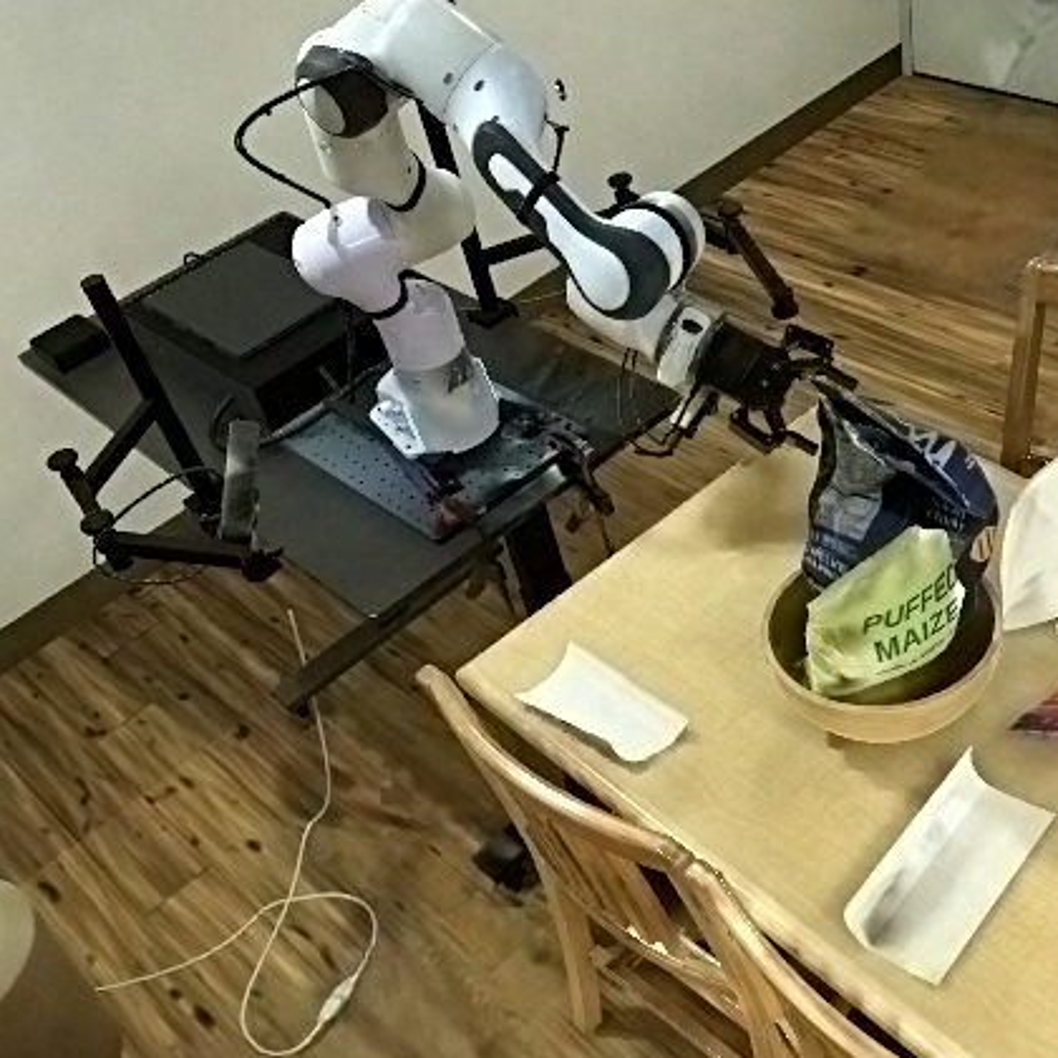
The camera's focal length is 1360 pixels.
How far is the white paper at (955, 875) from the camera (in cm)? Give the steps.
Actual size ≈ 11.7 cm
Edges: (902, 834), (992, 904)
Size in pixels = √((992 - 902)² + (904 - 834)²) = 114 px
Distance from the camera = focal length · actual size / size in pixels = 1360 · 11.7 / 114 = 139.6 cm
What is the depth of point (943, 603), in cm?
143.7
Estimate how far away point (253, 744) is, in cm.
289.3
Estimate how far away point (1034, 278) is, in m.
2.09
